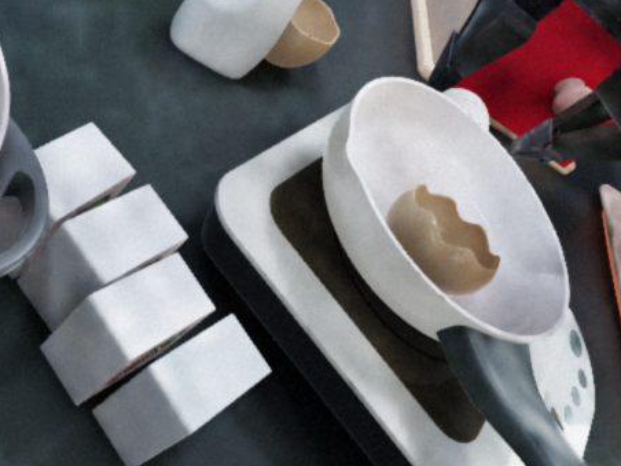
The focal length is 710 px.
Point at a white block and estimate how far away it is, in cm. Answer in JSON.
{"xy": [147, 307], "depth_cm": 19.5}
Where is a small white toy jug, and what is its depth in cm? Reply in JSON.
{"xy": [213, 19], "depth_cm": 31.2}
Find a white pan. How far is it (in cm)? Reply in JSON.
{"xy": [400, 121], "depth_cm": 31.0}
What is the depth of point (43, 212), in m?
0.178
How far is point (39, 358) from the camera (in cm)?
20.9
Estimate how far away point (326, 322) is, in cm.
23.9
